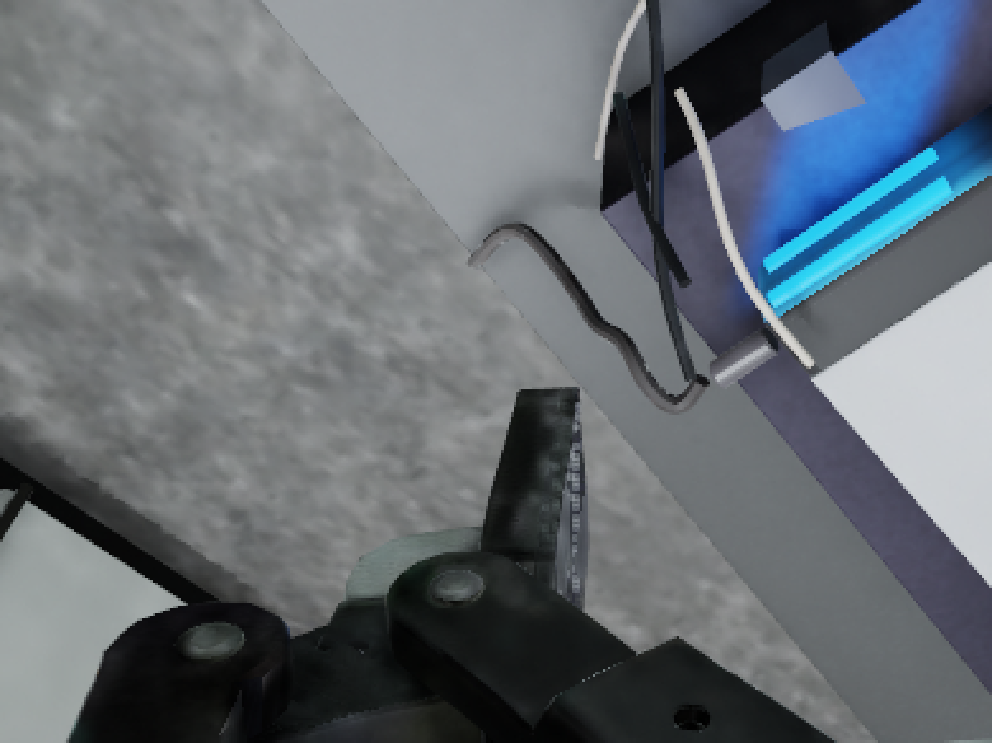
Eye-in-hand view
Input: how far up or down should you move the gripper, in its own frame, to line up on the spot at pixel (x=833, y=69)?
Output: down 2.5 centimetres
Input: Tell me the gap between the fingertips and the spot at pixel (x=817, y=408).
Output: 34.7 centimetres
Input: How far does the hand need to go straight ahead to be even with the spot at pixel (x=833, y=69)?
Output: 29.3 centimetres
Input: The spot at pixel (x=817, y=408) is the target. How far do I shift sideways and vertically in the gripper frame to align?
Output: right 2.2 centimetres, down 15.6 centimetres
